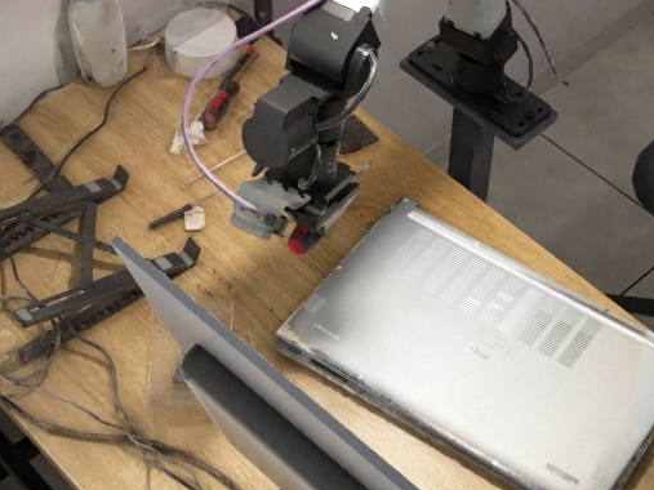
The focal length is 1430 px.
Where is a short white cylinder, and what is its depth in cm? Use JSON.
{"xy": [188, 16], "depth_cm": 190.5}
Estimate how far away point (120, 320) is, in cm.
164.1
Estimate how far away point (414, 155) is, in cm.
180.0
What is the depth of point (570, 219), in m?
2.700
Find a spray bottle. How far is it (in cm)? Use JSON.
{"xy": [87, 19], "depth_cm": 179.7}
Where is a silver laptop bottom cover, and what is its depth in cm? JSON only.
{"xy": [471, 325], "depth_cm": 159.5}
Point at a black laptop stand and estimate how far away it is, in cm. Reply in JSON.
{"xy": [54, 208], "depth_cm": 170.3}
